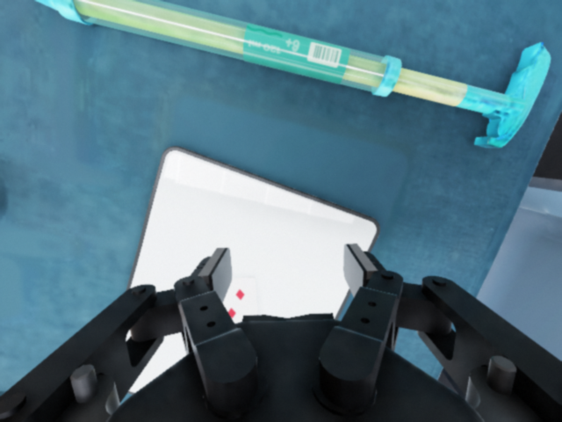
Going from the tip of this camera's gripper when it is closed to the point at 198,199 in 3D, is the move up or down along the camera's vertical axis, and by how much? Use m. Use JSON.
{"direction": "up", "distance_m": 0.041}

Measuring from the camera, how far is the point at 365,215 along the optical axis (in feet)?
0.824

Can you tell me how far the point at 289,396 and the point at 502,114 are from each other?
26.8 centimetres

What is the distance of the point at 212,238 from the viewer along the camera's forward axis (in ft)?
0.851

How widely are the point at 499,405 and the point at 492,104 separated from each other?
0.233 meters

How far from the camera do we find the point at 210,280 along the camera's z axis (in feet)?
0.384

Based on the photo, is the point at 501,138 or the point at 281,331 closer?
the point at 281,331

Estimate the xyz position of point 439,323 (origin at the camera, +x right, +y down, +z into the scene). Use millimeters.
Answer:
(61, 43, 99)

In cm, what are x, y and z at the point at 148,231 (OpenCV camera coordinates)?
(-13.3, 2.1, 25.9)

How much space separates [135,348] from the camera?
3.93 inches

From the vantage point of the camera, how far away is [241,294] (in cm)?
27.2

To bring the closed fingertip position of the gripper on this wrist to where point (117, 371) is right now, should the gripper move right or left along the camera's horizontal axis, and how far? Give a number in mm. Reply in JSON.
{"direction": "left", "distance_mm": 56}

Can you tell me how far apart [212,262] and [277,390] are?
0.079 m

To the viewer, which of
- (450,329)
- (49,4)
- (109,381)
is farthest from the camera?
(49,4)

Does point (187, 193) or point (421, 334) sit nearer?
point (421, 334)

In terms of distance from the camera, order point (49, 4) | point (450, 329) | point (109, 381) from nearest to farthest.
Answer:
point (109, 381), point (450, 329), point (49, 4)

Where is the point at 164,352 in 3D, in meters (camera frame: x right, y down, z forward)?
(-0.133, 0.161, 0.293)

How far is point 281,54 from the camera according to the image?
0.653 ft

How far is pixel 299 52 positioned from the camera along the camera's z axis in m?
0.198

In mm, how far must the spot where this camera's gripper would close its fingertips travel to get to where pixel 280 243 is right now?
105

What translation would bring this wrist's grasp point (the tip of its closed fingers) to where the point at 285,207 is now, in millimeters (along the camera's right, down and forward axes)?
(1, -33, 96)

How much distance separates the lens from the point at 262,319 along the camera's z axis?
0.087 meters

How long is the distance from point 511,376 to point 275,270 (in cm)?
21.5

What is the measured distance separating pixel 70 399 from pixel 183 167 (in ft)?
0.664

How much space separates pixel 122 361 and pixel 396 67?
0.243 meters

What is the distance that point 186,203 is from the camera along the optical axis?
0.824 ft
